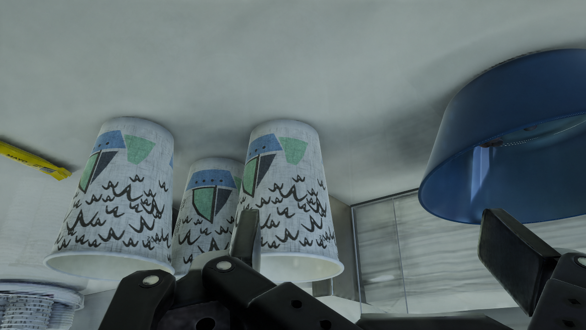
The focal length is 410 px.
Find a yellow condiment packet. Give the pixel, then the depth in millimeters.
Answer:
(11, 151), 357 millimeters

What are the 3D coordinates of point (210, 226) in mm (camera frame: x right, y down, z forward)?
(-70, 52, 344)

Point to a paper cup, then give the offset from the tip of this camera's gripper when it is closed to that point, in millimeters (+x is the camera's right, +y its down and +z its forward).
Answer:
[137,219], offset (-138, 17, 112)

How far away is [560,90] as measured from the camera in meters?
0.221

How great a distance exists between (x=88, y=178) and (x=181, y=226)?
0.292 feet

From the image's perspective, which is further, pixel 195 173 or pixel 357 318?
pixel 357 318

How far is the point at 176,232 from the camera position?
35.6 cm

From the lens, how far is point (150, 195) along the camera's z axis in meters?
0.298

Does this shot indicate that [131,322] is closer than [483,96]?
Yes

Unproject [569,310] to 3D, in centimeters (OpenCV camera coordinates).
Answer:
(5.9, 3.1, 8.7)

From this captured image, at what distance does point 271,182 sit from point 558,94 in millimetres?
183

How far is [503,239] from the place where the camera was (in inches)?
5.57

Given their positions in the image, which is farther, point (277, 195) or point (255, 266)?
point (277, 195)

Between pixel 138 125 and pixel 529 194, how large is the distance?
12.98 inches

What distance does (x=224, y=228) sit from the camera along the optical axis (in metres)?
0.346

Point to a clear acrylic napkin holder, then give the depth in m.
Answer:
(372, 252), 0.452 m

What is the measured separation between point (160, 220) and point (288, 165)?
0.102m

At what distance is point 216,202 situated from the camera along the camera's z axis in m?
0.357

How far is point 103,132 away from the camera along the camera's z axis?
1.052 ft

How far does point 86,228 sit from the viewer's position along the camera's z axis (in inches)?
10.64
